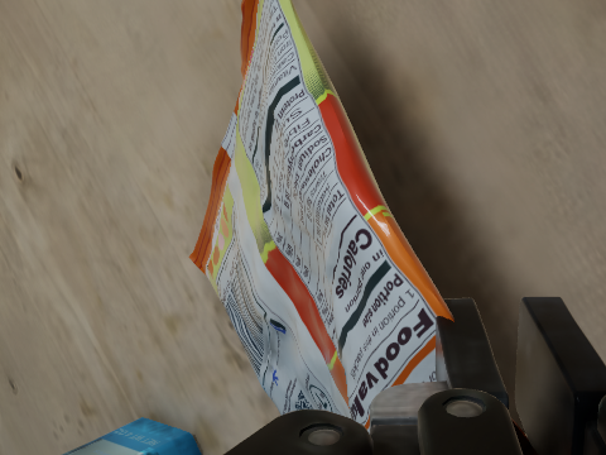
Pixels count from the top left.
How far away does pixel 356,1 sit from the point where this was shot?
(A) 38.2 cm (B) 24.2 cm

(B)

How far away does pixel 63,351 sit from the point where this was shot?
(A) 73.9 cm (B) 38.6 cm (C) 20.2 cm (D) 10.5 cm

(B)

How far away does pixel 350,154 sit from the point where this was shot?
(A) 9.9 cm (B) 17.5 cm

(B)

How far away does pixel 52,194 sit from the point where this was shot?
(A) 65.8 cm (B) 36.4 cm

(B)

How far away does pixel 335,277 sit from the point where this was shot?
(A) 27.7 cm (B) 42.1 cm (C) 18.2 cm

(C)

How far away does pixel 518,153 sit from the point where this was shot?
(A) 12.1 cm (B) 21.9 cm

(B)

